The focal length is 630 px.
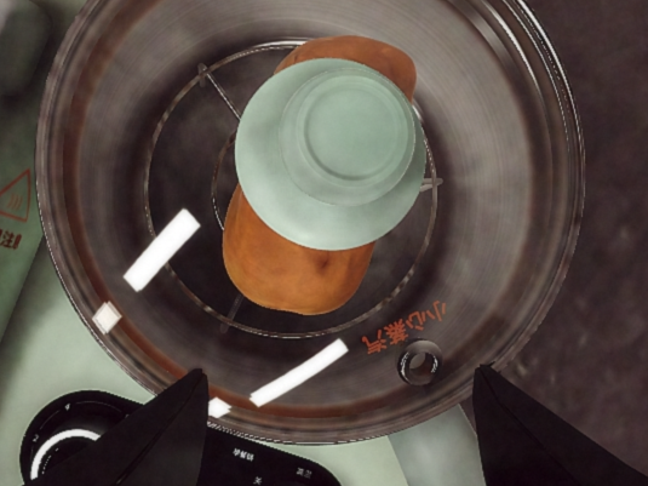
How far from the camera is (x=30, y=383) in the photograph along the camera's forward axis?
0.248 metres

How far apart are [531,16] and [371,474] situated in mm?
187

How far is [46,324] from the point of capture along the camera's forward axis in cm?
24.9

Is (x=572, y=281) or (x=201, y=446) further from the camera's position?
(x=572, y=281)

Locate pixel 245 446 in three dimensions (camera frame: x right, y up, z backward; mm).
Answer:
(-33, -84, -260)

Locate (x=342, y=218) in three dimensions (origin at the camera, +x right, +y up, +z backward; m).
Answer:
(0.004, 0.006, -0.159)

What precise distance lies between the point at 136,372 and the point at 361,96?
0.305 feet

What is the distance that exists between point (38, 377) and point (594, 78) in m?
0.317

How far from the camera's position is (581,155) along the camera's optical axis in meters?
0.188

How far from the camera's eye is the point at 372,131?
0.137 metres

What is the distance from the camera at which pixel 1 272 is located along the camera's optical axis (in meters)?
0.224

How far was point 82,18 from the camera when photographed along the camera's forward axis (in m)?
0.168

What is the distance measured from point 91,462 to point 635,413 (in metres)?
0.332

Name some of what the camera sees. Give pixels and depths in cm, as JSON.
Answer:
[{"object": "clear lid", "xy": [282, 190], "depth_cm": 15.7}]

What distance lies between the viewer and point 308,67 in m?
0.161

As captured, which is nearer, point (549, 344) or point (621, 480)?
point (621, 480)

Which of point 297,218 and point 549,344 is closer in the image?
point 297,218

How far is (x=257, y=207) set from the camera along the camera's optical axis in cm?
15.9
